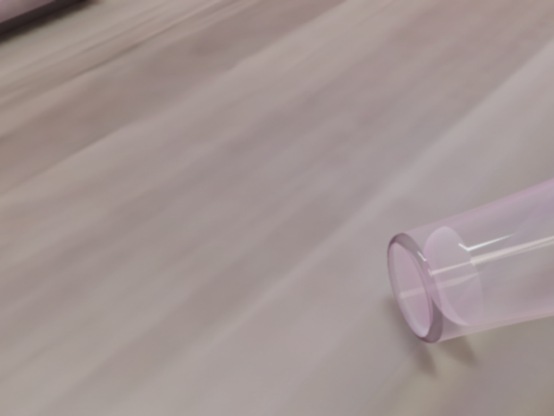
Please tell me the depth of the surface at [480, 142] as seen from the camera.
A) 1.9 inches
B) 8.9 inches
C) 4.1 inches
=> B
What's the camera depth reading for the surface at [346, 79]?
A) 5.9 inches
B) 10.1 inches
=> B
Depth-wise, the clear shot glass at [446, 272] or the surface at [553, 65]: which comes first?
A) the surface at [553, 65]
B) the clear shot glass at [446, 272]
=> B
What depth would a depth sensor at the camera report for the surface at [324, 223]?
A) 15.6 inches
B) 7.7 inches
=> B
What's the z-distance of the surface at [282, 89] from the camera?
A) 4.7 inches
B) 21.3 inches
C) 9.9 inches
=> C
I want to know how far the clear shot glass at [446, 272] is from the surface at [282, 89].
A) 3.2 inches
B) 4.7 inches
=> B
Distance of the surface at [342, 375] from the lens?
A) 6.2 inches
B) 3.6 inches
=> A
